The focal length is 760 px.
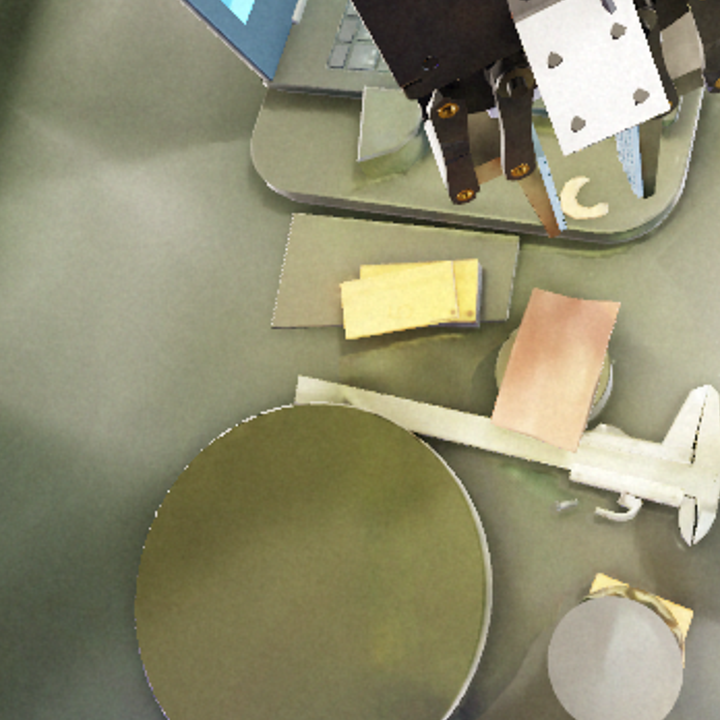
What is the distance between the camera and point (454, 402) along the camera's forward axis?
0.41 meters

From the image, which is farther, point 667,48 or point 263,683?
point 263,683

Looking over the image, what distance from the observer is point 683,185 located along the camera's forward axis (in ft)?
1.27

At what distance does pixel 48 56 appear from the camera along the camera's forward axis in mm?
599

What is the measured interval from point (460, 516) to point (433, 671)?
0.07m

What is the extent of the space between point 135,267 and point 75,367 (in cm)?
7.4

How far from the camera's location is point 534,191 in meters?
0.28

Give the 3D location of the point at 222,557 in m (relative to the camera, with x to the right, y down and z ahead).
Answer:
(-0.071, 0.106, 0.409)

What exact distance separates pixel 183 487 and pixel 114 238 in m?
0.19

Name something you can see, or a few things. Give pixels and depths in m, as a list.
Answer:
- round dark turntable (334,665): 0.370 m
- caliper (613,458): 0.364 m

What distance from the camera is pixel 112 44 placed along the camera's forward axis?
1.902ft

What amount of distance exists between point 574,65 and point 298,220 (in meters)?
0.30

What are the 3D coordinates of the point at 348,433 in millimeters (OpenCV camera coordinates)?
(-4, 40, 404)

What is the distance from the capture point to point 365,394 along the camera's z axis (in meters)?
0.42

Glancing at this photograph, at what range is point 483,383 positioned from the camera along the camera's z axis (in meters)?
0.41

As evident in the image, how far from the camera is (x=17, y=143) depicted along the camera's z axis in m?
0.58
